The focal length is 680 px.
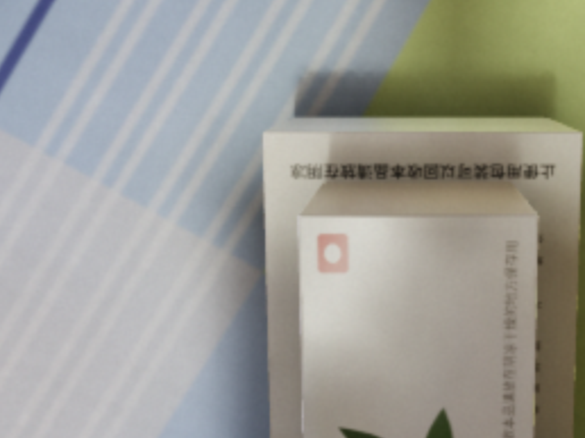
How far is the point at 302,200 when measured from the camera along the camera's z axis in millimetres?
131

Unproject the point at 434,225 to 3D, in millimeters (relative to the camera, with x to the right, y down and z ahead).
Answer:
(22, 1, 100)

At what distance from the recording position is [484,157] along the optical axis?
0.403 ft

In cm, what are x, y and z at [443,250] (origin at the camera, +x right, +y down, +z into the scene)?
(2.3, 0.5, 10.1)

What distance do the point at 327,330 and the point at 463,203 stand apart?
2.9cm

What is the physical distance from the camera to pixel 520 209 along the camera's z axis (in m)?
0.100

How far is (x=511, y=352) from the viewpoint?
0.102 metres

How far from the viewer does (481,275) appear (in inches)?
3.95

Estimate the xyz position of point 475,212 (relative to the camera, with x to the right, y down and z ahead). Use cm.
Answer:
(2.8, -0.1, 9.9)

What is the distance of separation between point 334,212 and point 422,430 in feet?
0.120

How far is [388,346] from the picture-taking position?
10.5cm

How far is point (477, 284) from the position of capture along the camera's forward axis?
0.331ft

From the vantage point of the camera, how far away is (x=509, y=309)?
0.101m

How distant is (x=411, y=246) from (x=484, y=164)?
1.24 inches

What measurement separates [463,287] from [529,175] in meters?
0.033

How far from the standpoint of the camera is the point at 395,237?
10.1 centimetres
